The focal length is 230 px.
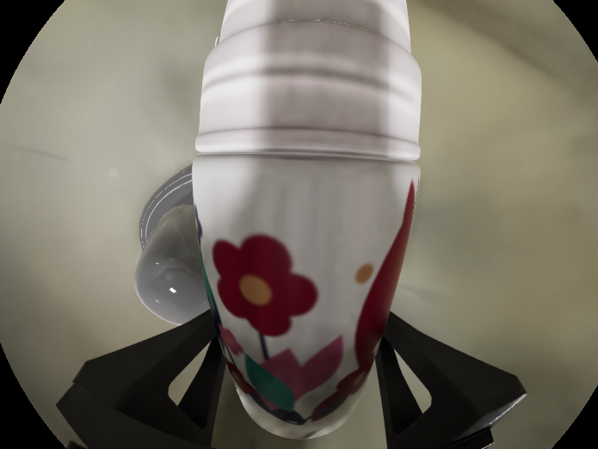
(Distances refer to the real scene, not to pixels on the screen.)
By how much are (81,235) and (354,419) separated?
0.276 meters

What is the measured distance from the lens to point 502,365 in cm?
9.7

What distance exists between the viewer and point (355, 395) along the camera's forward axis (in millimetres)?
75

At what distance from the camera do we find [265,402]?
0.065 metres

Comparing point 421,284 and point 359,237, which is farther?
point 421,284

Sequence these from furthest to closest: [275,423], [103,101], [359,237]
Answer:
[103,101], [275,423], [359,237]

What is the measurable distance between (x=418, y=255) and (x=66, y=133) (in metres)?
0.266

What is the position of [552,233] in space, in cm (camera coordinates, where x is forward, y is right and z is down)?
(7.6, 15.5, 0.6)

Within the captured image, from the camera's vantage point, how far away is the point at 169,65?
0.101m

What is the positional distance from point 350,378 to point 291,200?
6.3 centimetres

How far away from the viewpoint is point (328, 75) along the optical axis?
0.112 feet

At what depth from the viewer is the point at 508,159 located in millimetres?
88

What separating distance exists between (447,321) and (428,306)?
20 mm

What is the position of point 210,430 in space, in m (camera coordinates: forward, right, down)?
(0.063, -0.039, 0.087)

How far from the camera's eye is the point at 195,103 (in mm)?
123

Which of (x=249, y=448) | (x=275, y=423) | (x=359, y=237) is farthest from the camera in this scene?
(x=249, y=448)

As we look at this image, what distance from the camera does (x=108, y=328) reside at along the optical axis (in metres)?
0.137

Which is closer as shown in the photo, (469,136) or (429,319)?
(469,136)

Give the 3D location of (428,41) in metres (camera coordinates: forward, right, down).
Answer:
(0.079, 0.067, -0.097)

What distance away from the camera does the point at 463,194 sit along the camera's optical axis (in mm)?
117

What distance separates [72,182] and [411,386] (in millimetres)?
310

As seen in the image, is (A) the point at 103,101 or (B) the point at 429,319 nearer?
(A) the point at 103,101
